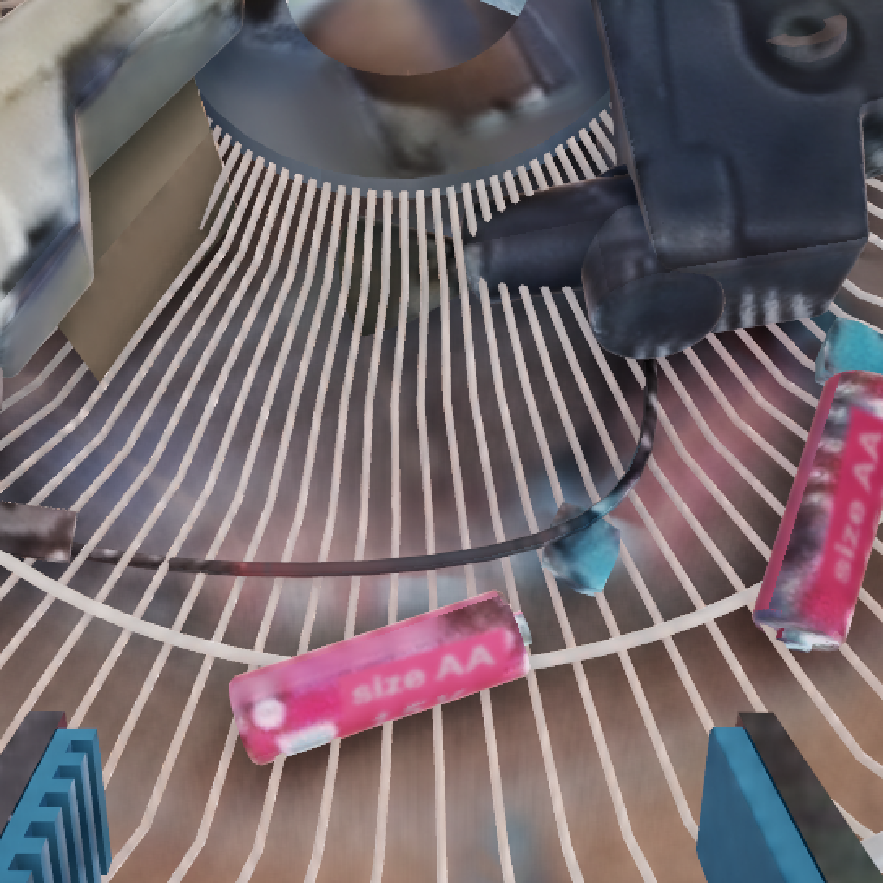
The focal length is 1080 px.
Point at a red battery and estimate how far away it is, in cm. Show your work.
Location: (486, 645)
Edges: (237, 724), (527, 627)
Size in the image = √((527 - 237)² + (724 - 627)²) = 306 px
Real size ≈ 4.6 cm
Distance = focal length · real size / size in the image = 1080 · 4.6 / 306 = 16.2 cm
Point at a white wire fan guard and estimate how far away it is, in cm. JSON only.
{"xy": [453, 142], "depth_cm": 18.8}
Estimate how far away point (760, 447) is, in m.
0.185
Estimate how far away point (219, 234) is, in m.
0.205
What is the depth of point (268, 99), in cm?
19.3
